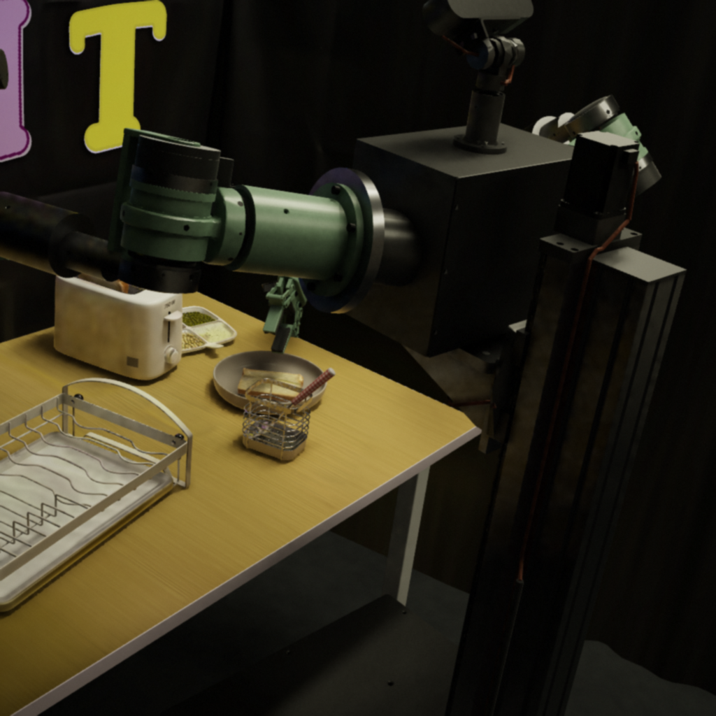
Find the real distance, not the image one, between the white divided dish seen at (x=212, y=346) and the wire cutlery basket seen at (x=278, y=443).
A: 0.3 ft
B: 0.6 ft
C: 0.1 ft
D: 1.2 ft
D
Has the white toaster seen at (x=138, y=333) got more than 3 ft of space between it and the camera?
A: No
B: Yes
B
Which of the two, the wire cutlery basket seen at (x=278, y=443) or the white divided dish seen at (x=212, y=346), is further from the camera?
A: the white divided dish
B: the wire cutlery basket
A
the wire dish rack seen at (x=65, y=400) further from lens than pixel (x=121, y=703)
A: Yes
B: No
B
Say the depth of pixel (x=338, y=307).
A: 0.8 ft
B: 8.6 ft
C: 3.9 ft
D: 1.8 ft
C
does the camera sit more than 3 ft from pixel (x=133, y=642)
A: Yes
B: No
A
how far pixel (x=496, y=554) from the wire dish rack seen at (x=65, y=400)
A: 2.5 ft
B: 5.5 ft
A
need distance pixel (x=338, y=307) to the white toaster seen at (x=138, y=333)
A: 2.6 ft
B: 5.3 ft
A
